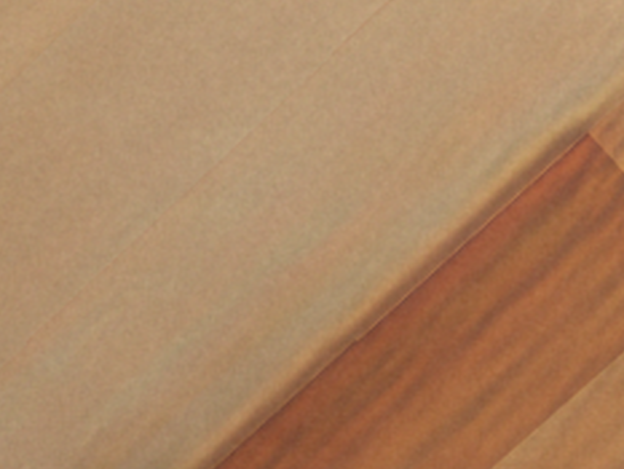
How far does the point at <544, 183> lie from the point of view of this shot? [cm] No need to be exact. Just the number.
27
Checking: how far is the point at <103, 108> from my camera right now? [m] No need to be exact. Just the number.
0.26
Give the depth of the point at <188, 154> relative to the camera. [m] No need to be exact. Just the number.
0.27
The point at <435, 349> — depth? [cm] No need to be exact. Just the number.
27
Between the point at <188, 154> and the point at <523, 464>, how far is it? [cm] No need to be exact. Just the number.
7
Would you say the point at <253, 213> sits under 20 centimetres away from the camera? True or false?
false
